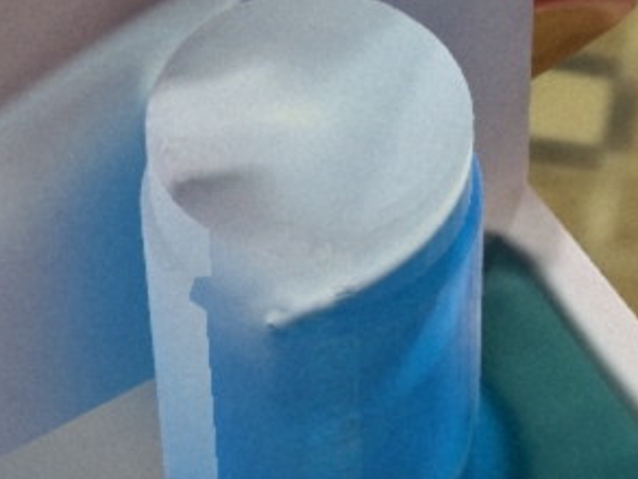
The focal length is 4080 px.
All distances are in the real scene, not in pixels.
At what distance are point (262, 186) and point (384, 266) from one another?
0.04m

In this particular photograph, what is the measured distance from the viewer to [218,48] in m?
1.05

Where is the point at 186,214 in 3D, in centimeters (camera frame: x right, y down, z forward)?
(-3.4, -0.6, 102.8)

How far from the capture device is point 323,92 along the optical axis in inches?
41.01

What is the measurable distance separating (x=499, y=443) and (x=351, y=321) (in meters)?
0.15

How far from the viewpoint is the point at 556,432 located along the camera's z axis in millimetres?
1183

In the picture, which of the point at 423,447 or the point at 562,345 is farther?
the point at 562,345

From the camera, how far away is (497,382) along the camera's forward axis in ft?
3.92

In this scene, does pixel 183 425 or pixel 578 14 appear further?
pixel 578 14

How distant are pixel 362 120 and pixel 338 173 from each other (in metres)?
0.02

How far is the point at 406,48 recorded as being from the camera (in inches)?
41.29

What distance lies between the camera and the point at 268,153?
103.1 cm

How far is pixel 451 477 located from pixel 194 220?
142 mm

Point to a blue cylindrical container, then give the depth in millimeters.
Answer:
(364,408), 1072 millimeters

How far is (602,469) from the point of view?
46.26 inches

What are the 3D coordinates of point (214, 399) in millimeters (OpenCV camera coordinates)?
(-28, 42, 1080)

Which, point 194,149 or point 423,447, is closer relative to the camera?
point 194,149

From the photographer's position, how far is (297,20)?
1.05m
